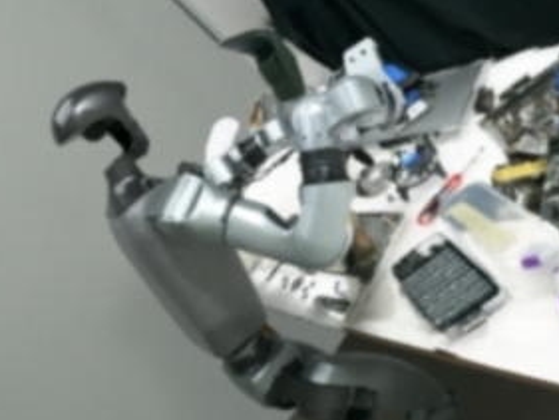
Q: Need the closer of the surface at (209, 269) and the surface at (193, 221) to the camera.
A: the surface at (193, 221)
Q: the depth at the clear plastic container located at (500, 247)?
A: 580 mm
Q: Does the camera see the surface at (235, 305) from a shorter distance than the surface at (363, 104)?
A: no
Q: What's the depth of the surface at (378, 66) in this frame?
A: 602 mm
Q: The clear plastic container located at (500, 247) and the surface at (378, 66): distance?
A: 271 mm
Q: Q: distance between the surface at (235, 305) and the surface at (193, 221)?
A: 192 mm
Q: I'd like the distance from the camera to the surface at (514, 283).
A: 565 mm
